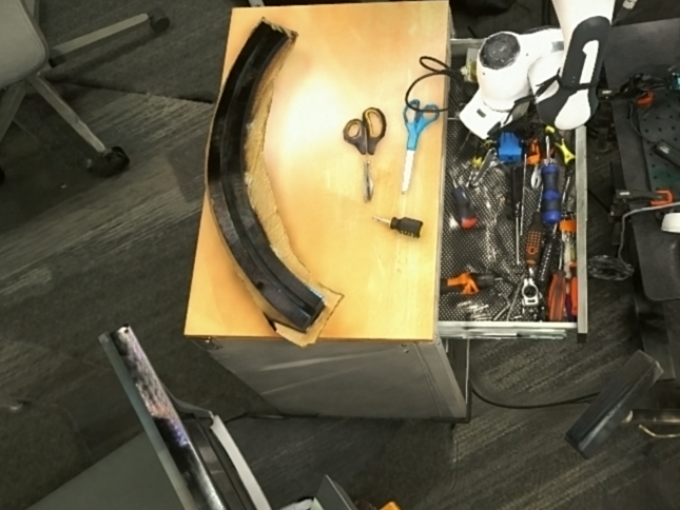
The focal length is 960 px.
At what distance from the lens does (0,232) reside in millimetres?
2992

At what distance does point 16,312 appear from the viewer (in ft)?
9.457

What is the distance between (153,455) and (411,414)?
609 millimetres

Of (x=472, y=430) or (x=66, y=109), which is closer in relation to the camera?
(x=472, y=430)

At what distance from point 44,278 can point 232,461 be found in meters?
1.133

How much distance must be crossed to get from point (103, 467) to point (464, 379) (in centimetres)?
83.6

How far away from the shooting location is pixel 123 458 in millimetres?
2144

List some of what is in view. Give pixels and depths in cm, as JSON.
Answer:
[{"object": "blue-handled screwdriver", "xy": [548, 207], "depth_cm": 180.9}, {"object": "open drawer", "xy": [579, 133], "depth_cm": 183.0}, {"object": "black curved track", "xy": [244, 86], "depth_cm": 186.5}]

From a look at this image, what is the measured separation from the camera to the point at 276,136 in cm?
188.9

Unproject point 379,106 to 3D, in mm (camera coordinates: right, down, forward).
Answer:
(76, -289, 1866)

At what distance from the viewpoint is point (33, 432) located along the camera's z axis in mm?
2737

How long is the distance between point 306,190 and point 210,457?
0.548m

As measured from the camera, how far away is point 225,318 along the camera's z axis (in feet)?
5.822

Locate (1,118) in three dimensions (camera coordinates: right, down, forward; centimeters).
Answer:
(-103.3, -41.9, 301.1)

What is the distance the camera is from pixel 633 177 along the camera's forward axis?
6.031 feet

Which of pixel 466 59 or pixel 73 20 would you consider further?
pixel 73 20

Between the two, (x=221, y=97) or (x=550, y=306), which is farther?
(x=221, y=97)

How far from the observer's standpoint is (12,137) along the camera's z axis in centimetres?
311.1
